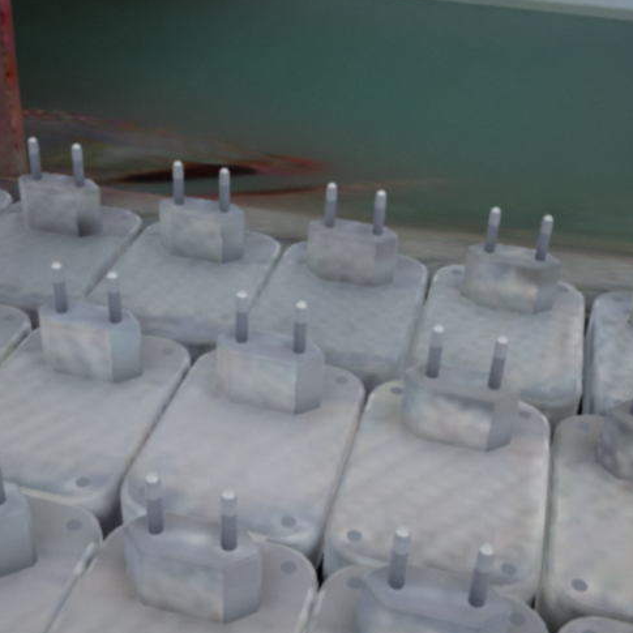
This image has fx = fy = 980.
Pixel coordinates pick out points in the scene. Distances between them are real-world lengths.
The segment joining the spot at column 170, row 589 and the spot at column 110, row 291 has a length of 4.1 inches.
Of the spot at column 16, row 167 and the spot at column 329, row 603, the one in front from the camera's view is the spot at column 329, row 603.
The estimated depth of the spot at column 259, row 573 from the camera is 9.3 inches.
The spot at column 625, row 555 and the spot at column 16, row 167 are 12.9 inches apart.
